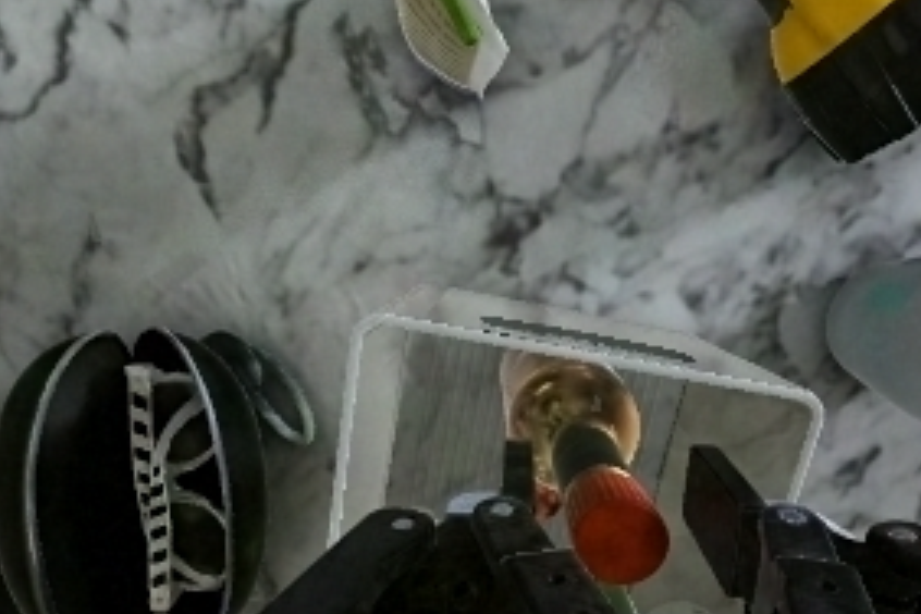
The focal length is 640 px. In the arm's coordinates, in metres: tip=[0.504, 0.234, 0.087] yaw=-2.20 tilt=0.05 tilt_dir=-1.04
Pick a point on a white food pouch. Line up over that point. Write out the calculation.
White food pouch: at (426, 14)
Going straight down, the gripper lands at: (552, 356)
Gap right in the image ≈ -0.057 m
Gap up in the image ≈ 0.133 m
Image right, in the arm's axes = (cos(yaw), sin(yaw)) = (cos(-2.20), sin(-2.20)) = (-0.589, -0.808)
Image up, in the arm's axes = (-sin(yaw), cos(yaw)) = (0.808, -0.589)
Move = gap right · image right + gap up · image up = -0.057 · (-0.589, -0.808) + 0.133 · (0.808, -0.589) = (0.141, -0.032) m
Target = tip + move = (0.504, 0.234) + (0.141, -0.032) = (0.645, 0.202) m
Distance to move = √(0.141² + (-0.032)²) = 0.145 m
Already lined up (within 0.02 m)? 0.145 ≥ 0.02, so no
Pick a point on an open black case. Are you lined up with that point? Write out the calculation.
Open black case: at (63, 455)
Going straight down, the gripper lands at: (552, 356)
Gap right in the image ≈ -0.232 m
Gap up in the image ≈ -0.050 m
Image right, in the arm's axes = (cos(yaw), sin(yaw)) = (cos(-2.20), sin(-2.20)) = (-0.589, -0.808)
Image up, in the arm's axes = (-sin(yaw), cos(yaw)) = (0.808, -0.589)
Move = gap right · image right + gap up · image up = -0.232 · (-0.589, -0.808) + (-0.050) · (0.808, -0.589) = (0.096, 0.217) m
Target = tip + move = (0.504, 0.234) + (0.096, 0.217) = (0.600, 0.451) m
Distance to move = √(0.096² + 0.217²) = 0.237 m
Lined up (within 0.02 m)? 0.237 ≥ 0.02, so no
